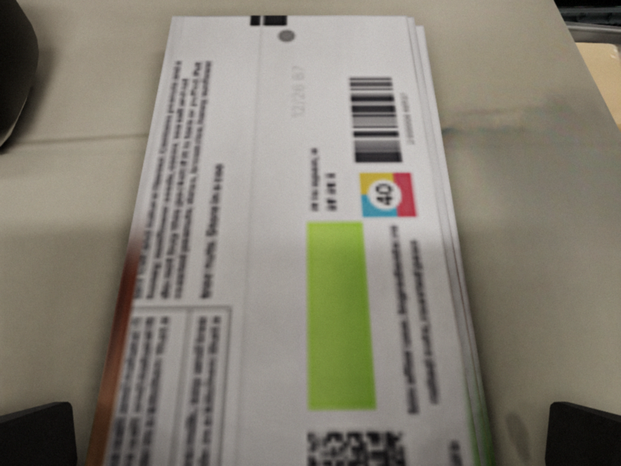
You point straight at point (230, 225) after moving 2 cm to the left and 4 cm up.
In gripper coordinates, the offset from the fingertips to point (137, 350) is 4 cm to the left, 1 cm up and 1 cm forward.
With respect to the gripper tips, the lateral displacement of point (227, 328) is 2 cm to the left.
